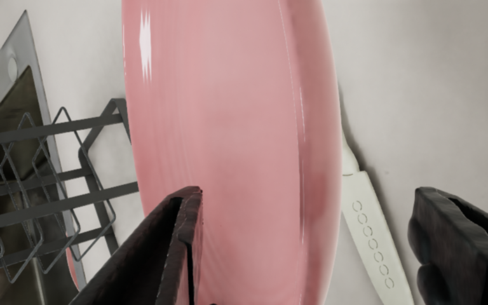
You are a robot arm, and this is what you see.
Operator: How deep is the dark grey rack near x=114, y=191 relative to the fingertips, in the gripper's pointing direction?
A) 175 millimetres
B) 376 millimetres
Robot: B
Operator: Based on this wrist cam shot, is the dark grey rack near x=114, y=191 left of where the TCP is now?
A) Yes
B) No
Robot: A
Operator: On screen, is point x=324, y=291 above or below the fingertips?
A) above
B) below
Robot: B
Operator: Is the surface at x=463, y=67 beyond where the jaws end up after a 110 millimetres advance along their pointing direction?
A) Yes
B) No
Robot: A
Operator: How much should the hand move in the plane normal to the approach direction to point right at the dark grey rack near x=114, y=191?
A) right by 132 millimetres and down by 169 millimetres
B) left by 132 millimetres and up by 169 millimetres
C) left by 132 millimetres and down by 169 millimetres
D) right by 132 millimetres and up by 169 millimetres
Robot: C
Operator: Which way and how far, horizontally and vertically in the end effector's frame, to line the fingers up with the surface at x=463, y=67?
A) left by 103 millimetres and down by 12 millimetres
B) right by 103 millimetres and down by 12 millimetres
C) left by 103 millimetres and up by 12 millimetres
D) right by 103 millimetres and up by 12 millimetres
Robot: B
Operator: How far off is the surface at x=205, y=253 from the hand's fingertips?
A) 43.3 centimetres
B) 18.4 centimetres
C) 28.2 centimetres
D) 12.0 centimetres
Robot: D
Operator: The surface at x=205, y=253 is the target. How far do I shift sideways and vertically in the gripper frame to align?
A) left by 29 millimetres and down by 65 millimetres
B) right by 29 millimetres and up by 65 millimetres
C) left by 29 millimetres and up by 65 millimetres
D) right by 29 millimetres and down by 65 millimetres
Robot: A
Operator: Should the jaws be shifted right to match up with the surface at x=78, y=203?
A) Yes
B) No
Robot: B
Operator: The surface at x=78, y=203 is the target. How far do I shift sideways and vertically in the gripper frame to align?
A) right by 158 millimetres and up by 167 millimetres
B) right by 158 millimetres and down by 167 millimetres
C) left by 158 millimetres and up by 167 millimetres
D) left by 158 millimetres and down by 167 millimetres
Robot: D
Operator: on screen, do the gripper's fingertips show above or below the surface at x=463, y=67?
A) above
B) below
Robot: B
